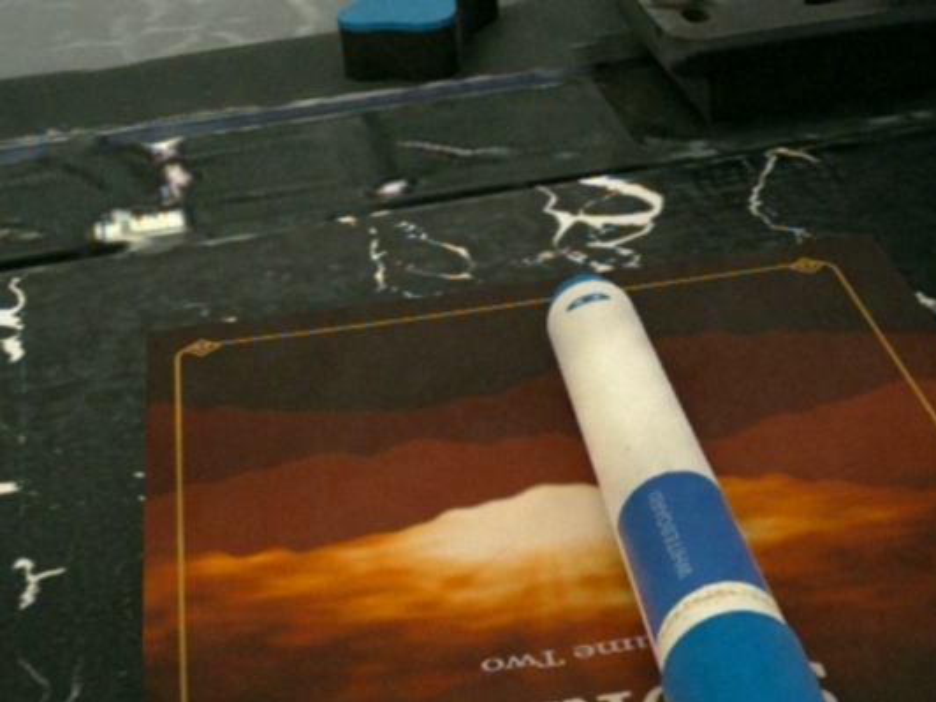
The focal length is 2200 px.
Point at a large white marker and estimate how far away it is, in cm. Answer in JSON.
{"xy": [655, 502], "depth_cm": 30.3}
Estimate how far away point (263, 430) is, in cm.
36.6
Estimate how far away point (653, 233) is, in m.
0.48
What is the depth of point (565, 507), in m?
0.34
